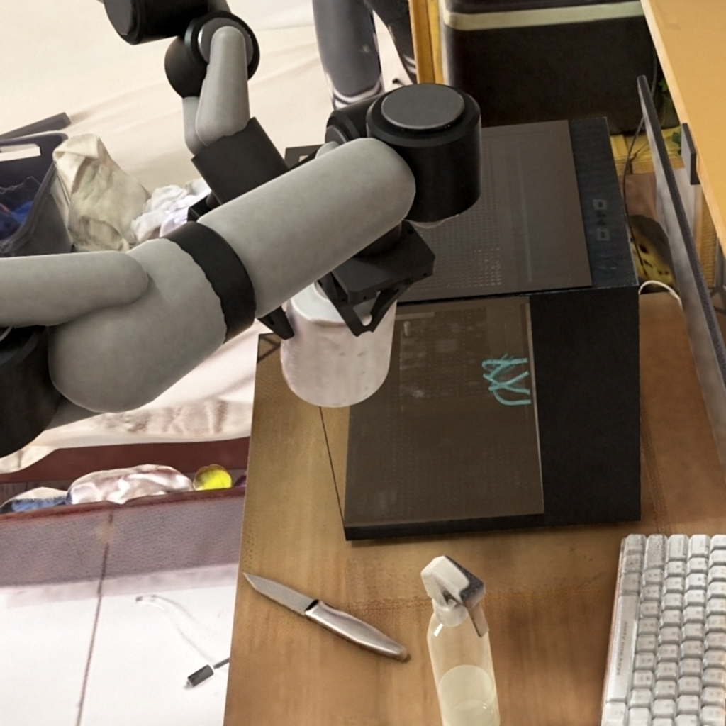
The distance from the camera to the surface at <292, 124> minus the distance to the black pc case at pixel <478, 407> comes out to 1.14 m.
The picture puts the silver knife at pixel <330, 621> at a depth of 1.33 m.
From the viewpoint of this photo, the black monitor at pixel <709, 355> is 0.85 m away.
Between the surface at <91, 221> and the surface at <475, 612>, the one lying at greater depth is the surface at <91, 221>.
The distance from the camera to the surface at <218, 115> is 1.03 m.
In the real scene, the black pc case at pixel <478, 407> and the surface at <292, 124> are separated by 1.24 m, point to point.
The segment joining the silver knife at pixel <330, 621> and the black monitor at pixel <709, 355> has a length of 0.59 m.
